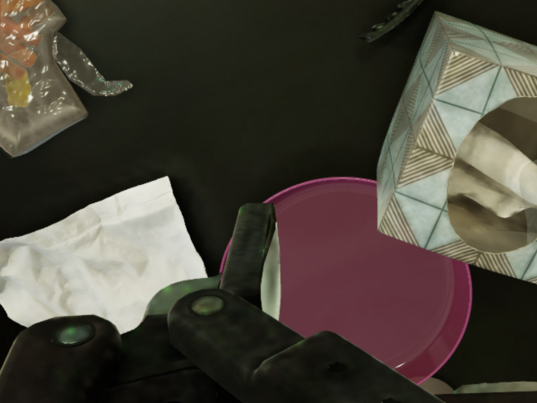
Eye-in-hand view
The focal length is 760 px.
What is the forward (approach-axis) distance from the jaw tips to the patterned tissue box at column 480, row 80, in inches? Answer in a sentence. The along-axis distance from the fingertips to the patterned tissue box at column 480, row 80 works out to 8.8 in.
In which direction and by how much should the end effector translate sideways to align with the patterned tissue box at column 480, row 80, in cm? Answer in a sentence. For the fingers to line up with the patterned tissue box at column 480, row 80, the hand should shift 5.1 cm right.
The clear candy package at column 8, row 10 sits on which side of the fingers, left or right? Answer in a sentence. Horizontally, the clear candy package at column 8, row 10 is offset from the gripper to the left.
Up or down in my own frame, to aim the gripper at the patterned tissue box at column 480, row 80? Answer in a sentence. To aim directly at the patterned tissue box at column 480, row 80, the end effector must shift, in its own frame, down.
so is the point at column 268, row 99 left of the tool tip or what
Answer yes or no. yes
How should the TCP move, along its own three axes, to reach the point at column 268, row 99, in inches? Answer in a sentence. Measured from the fingertips in gripper coordinates, the point at column 268, row 99 lies 2.8 in left, 3.2 in down and 14.3 in forward.
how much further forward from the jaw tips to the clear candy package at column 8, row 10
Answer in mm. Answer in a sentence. In the pointing direction, the distance still to close between the jaws and the clear candy package at column 8, row 10 is 359 mm.
